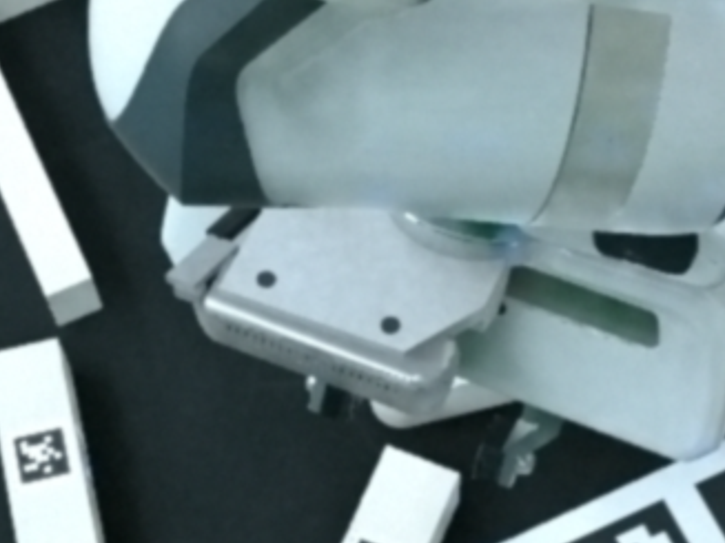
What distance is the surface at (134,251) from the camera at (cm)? 85.3 cm.
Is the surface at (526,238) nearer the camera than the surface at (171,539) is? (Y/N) Y.
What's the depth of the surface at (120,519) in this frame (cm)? 80.2 cm.
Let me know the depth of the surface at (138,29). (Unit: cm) 47.3 cm.
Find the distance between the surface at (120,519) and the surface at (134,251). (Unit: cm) 11.9 cm.
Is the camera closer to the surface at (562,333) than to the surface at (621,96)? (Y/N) N.
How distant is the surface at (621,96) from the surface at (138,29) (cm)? 11.4 cm.
